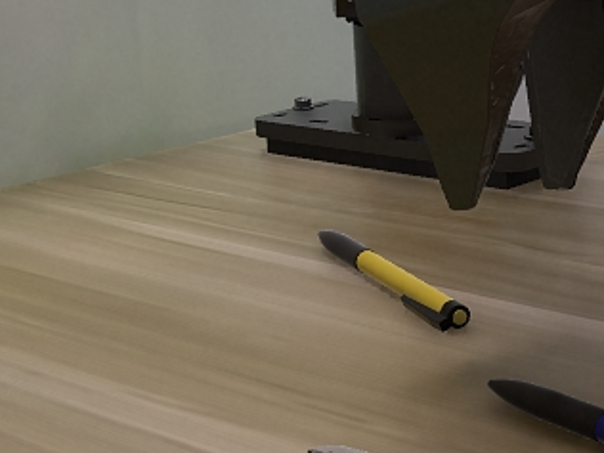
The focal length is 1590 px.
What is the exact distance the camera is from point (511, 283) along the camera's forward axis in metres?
0.666

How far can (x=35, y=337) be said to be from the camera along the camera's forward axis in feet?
2.099

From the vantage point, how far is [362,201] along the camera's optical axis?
2.692 ft

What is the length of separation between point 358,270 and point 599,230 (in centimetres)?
12.3

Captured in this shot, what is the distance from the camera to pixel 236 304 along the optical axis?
0.664 m

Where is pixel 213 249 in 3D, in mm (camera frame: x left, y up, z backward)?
(42, -11, -750)

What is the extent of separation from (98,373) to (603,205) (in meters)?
0.300

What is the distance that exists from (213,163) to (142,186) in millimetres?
60

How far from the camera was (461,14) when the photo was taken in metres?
0.493

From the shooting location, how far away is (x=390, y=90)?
87.0 cm

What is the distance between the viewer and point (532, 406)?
514 mm

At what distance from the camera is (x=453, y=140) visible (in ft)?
1.759

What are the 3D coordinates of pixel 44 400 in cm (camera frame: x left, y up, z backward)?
(9.2, -6.2, -56.9)

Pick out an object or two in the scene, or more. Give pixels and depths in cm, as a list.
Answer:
- yellow pen (421, 295): 63.2 cm
